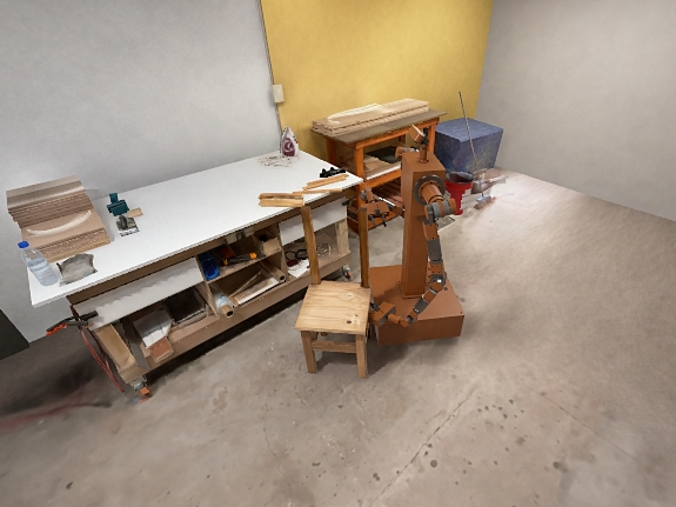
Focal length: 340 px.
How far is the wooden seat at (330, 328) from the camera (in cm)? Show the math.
Real size ≈ 39.0 cm
Edge pixels: (294, 327), (367, 330)
Apparent size = √((367 − 294)² + (330 − 327)²) = 73 px
Depth = focal length × real size / apparent size = 340 × 39.0 / 73 = 181.6 cm
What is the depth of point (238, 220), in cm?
193.2
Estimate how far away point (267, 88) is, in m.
2.688
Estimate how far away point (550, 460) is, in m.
1.695
